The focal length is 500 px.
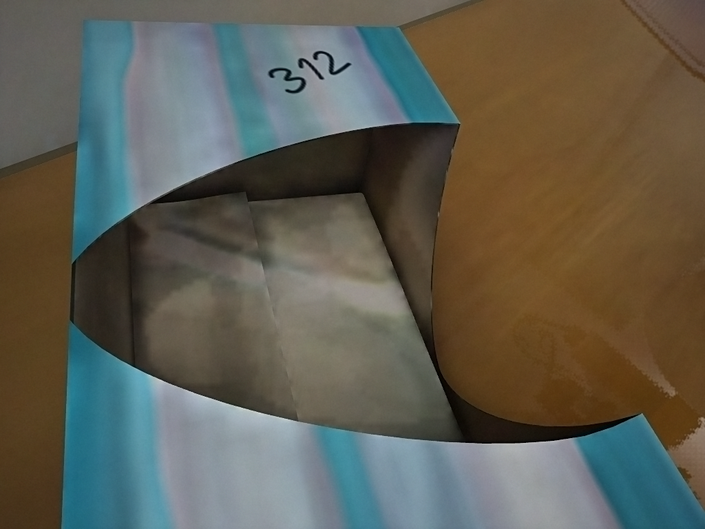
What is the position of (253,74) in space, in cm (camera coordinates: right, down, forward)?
(-3.3, -6.3, 16.6)

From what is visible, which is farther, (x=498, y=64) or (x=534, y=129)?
(x=498, y=64)

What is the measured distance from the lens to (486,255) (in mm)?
272

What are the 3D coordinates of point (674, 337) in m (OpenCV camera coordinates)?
(0.166, 0.038, 0.260)

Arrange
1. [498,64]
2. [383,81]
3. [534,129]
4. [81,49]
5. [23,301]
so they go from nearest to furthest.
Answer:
[383,81]
[23,301]
[81,49]
[534,129]
[498,64]

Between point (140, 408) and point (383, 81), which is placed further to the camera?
point (383, 81)

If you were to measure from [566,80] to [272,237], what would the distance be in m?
0.309

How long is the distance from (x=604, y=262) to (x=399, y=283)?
5.26 inches

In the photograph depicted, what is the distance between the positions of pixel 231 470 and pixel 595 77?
446 mm

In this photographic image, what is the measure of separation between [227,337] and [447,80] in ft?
0.897

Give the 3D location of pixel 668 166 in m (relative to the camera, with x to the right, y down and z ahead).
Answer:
(0.225, -0.070, 0.358)

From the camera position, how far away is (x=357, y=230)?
9.68 inches

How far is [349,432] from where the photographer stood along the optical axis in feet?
0.322

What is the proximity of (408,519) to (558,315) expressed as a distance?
0.191 metres

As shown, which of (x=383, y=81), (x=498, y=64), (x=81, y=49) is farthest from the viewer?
(x=498, y=64)

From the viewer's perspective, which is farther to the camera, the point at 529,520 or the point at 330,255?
the point at 330,255

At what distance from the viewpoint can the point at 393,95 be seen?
6.79 inches

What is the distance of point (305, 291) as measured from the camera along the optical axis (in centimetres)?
21.8

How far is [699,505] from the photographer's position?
0.335ft

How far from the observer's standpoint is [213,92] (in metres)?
0.156

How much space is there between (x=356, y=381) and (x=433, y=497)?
0.104 meters

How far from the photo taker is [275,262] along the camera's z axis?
0.738ft

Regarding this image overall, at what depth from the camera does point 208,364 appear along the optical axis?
7.42 inches
